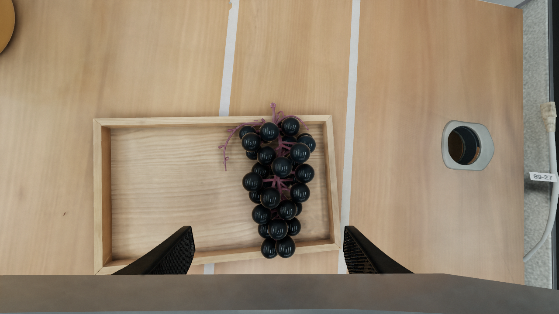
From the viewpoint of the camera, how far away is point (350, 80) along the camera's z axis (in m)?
0.29

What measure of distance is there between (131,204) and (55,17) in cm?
23.2

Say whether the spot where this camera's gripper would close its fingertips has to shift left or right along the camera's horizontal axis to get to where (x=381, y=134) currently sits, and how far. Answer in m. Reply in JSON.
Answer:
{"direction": "right", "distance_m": 0.144}

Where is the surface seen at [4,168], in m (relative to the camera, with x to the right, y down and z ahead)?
(-0.296, 0.012, 0.234)

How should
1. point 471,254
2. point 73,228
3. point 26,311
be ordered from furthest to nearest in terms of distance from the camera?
point 471,254 → point 73,228 → point 26,311

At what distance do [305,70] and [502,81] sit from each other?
0.30 m

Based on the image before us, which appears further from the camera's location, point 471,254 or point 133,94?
point 471,254

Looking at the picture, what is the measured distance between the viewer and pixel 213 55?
271mm

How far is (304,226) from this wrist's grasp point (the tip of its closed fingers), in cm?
12.8

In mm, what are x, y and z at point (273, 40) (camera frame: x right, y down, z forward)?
(-8, -150, 282)

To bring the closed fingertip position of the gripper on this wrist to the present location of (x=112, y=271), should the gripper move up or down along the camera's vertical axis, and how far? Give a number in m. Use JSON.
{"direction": "down", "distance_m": 0.064}

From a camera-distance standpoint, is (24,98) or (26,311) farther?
(24,98)

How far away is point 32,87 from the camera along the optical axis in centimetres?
24.3

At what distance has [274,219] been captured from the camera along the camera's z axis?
22.0 centimetres

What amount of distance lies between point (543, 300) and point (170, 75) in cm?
30.9

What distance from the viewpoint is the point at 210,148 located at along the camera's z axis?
9.97 inches

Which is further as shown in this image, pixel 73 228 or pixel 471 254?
pixel 471 254

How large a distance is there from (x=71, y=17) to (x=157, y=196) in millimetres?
230

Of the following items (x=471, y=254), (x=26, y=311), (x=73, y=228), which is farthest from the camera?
(x=471, y=254)

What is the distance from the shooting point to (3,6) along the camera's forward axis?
0.23 meters

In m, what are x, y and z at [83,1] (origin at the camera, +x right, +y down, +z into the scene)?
(-0.229, -0.182, 0.255)

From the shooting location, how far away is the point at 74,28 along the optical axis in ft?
0.82

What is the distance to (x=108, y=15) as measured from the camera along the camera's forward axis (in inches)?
10.13

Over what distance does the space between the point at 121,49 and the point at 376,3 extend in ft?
1.11

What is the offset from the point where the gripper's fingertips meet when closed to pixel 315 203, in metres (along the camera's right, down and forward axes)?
(0.051, 0.006, 0.122)

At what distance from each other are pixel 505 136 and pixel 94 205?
20.98 inches

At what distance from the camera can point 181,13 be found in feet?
0.88
